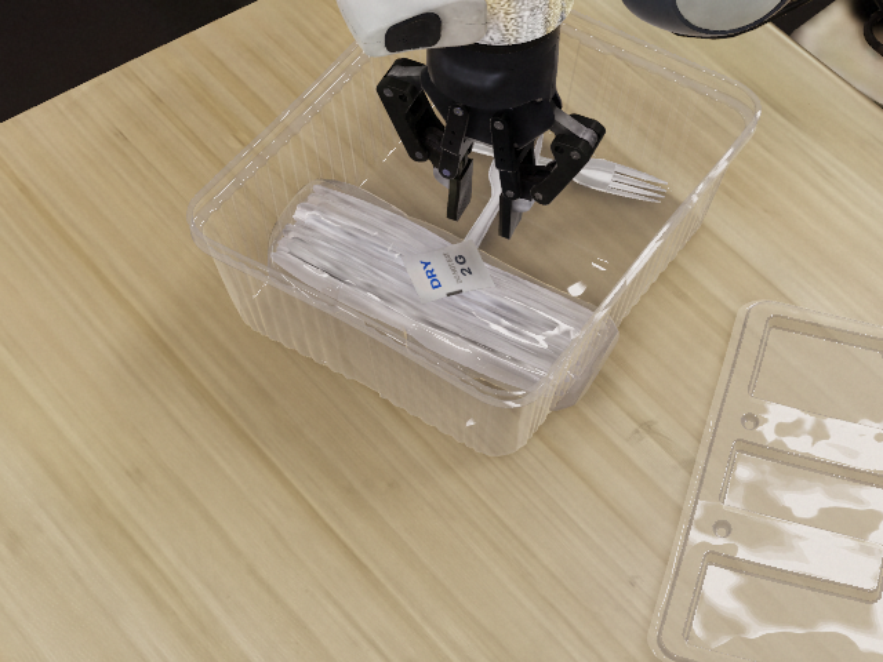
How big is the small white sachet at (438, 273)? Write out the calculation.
Real size ≈ 4.5 cm
Edges: (411, 280), (484, 262)
Size in pixels = √((484 − 411)² + (280 − 262)²) = 75 px
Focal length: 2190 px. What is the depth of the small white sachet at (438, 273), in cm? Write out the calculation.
Depth = focal length × real size ÷ size in pixels = 2190 × 4.5 ÷ 75 = 131.4 cm
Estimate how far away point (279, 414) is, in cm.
126.6
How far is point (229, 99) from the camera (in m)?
1.432
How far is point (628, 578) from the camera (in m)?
1.198
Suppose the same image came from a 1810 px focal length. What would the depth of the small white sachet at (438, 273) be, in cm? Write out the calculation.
Depth = focal length × real size ÷ size in pixels = 1810 × 4.5 ÷ 75 = 108.6 cm
